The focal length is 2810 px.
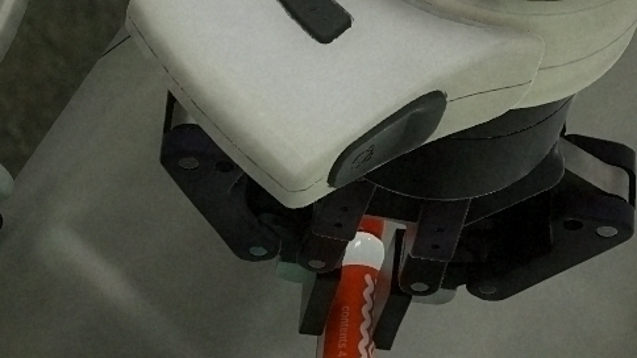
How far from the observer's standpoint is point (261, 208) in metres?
0.793

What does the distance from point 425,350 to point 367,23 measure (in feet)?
1.666

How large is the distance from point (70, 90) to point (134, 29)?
1458mm

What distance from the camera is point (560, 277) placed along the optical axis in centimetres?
108.0

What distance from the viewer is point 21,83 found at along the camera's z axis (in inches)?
81.51

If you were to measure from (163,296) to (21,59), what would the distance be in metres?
0.626

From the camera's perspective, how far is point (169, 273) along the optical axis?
59.65 inches

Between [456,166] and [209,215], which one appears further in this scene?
[209,215]

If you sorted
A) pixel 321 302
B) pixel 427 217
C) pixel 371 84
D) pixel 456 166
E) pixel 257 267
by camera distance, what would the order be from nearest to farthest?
1. pixel 371 84
2. pixel 456 166
3. pixel 427 217
4. pixel 321 302
5. pixel 257 267

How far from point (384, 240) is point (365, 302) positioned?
0.440 meters

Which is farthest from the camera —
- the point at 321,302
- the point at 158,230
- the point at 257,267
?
the point at 158,230

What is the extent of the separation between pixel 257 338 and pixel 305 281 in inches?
19.66

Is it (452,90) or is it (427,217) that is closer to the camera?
(452,90)

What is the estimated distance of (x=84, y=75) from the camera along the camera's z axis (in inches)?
83.24

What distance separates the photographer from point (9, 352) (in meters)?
1.654

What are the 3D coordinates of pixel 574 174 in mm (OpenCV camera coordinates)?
(69, -1, 757)

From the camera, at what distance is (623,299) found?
101.7cm

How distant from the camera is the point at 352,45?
0.634m

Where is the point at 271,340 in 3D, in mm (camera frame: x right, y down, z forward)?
(-22, 74, 1293)

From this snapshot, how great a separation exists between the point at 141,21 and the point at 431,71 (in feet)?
0.224

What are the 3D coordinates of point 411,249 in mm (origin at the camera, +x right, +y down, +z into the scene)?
(26, 19, 777)

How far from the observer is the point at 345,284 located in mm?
838

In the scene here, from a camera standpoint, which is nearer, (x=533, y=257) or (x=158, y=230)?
(x=533, y=257)
